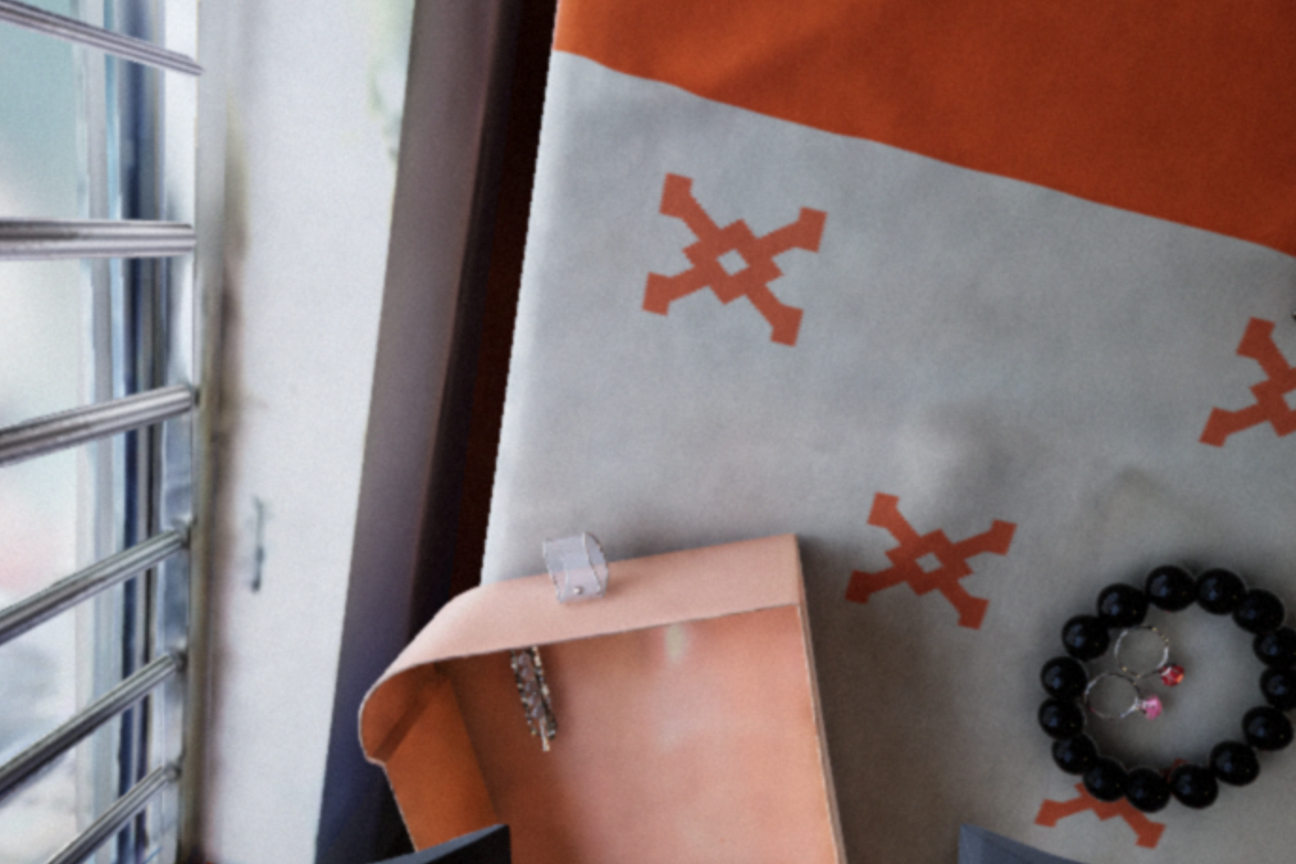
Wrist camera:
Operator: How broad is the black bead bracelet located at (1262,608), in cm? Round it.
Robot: 9 cm.
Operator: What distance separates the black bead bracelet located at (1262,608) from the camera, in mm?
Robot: 243 mm.
